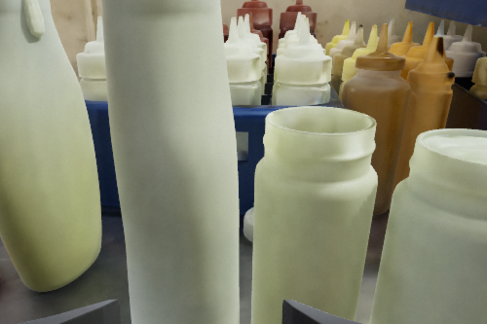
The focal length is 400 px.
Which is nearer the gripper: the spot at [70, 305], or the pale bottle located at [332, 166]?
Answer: Go with the pale bottle located at [332, 166].
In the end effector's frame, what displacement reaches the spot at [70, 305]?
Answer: It's 10.5 centimeters left, 8.1 centimeters down and 15.5 centimeters forward.
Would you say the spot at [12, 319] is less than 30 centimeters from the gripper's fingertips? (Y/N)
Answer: Y
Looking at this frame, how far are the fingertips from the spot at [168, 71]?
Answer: About 8.4 centimeters.
